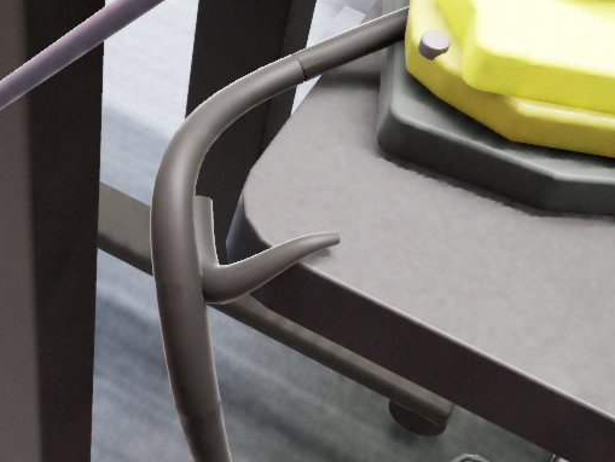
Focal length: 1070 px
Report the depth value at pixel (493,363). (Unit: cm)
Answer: 23.9 cm.
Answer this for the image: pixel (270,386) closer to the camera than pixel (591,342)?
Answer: No.
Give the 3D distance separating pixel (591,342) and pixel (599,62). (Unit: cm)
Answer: 6.3 cm.
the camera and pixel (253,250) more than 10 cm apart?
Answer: Yes.
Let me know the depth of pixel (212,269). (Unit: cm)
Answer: 25.2 cm.
